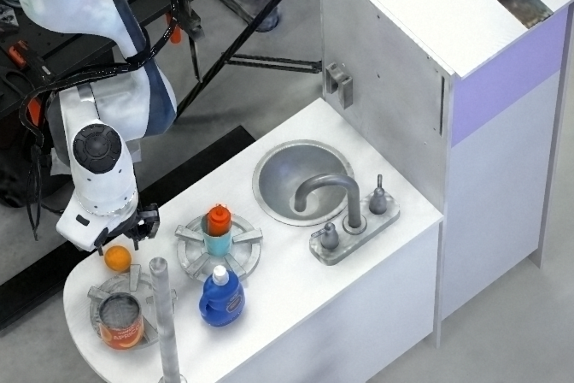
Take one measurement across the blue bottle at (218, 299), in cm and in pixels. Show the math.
True size: about 7.4 cm
Edges: (199, 304), (244, 293)
Apparent size = sqrt((244 - 199)^2 + (304 - 293)^2) = 46 px
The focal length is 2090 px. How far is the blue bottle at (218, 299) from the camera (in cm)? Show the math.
Distance = focal length * true size / apparent size = 2090 * 7.4 / 46 = 336.2 cm
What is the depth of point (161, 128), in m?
2.991
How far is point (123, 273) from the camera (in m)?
3.262
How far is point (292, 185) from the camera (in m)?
3.405
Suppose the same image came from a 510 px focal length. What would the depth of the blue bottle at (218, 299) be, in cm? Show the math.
Distance = focal length * true size / apparent size = 510 * 7.4 / 46 = 82.0 cm
